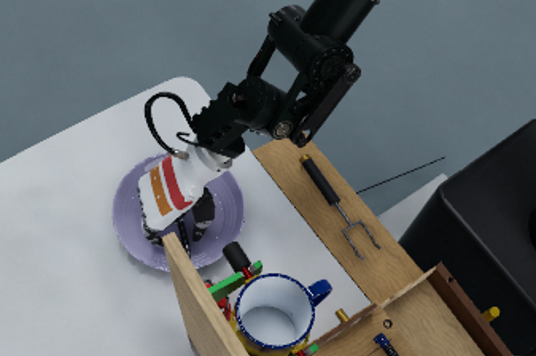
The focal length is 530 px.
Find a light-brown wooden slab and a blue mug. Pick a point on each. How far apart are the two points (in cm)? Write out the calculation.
Light-brown wooden slab: pixel (385, 269), depth ≈ 78.4 cm
Blue mug: pixel (275, 305), depth ≈ 53.5 cm
Difference across the image ≈ 13.9 cm
Depth difference = 78.4 - 53.5 = 24.9 cm
Straight-line distance = sqrt(difference across the image^2 + depth difference^2) = sqrt(13.9^2 + 24.9^2) = 28.5 cm
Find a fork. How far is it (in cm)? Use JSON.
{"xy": [322, 181], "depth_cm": 82.3}
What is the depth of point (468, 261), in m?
0.814
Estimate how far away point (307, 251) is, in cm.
77.5
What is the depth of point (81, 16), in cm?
187.0
